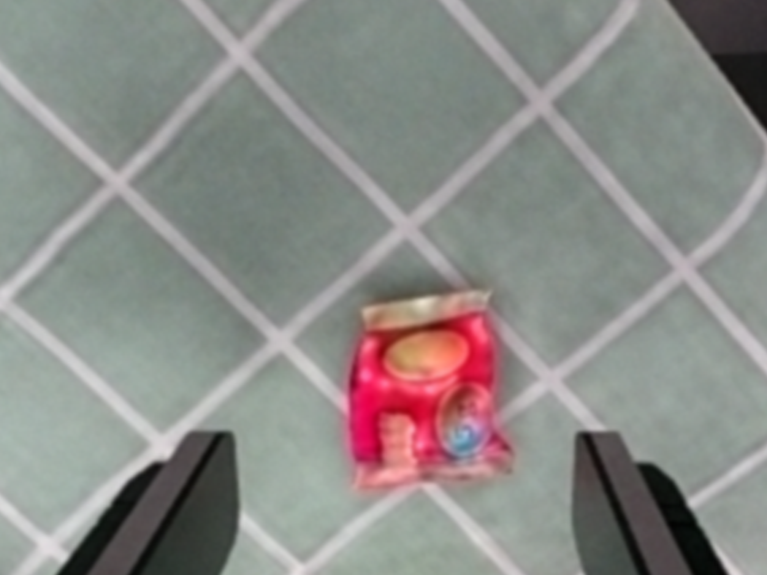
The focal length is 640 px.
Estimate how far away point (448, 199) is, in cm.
13.6
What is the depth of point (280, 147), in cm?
13.4
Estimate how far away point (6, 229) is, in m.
0.138
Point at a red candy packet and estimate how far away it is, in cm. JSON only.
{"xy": [448, 364], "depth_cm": 13.4}
